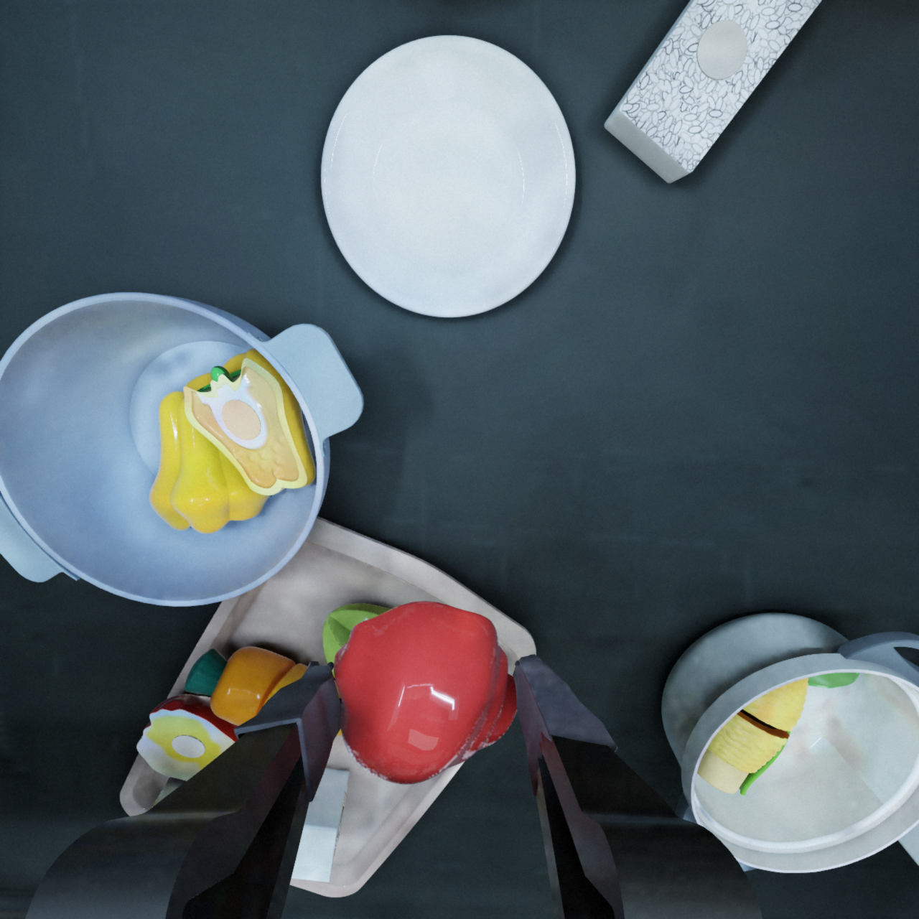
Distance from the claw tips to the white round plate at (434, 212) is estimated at seven inches.
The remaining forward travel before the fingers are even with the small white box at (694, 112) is three inches.
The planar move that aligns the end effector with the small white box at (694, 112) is four inches right and seven inches up.
